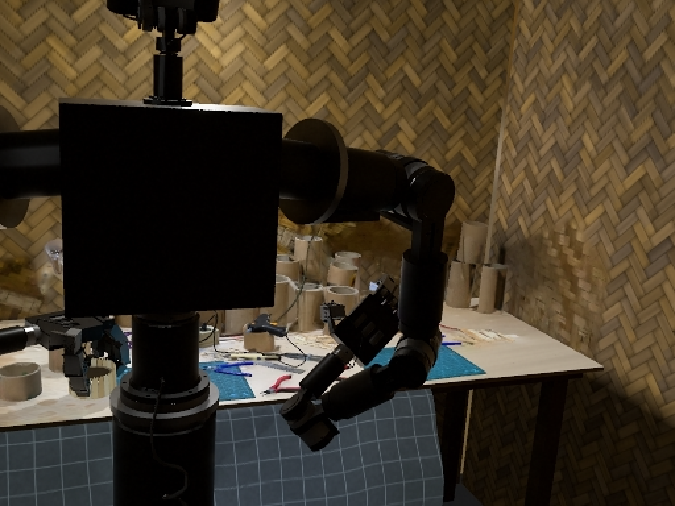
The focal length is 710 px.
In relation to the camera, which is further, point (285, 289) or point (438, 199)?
point (285, 289)

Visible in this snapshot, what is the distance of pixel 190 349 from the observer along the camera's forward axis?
105.7 cm

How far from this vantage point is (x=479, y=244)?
230.5 centimetres

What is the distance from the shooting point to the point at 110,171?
0.911 m

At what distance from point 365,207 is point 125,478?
557mm

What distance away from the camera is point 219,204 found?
972 mm

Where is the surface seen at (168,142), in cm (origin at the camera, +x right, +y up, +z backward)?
(-22.1, 14.3, -92.8)

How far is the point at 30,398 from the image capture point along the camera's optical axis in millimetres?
1519

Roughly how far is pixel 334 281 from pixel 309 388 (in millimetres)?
680

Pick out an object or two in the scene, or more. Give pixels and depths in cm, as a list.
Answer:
- black glue gun [264, 320]: 188.8 cm
- short cardboard ring [19, 378]: 149.6 cm

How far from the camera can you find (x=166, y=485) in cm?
105.5

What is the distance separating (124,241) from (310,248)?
1169 mm

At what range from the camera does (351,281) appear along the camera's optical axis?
2.082 metres

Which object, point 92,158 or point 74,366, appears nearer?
point 92,158

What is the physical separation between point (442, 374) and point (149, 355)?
945 mm

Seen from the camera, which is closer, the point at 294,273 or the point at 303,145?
the point at 303,145

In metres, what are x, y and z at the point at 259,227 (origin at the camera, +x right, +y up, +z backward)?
(-0.110, 0.036, -1.000)

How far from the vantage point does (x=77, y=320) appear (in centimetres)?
148.6
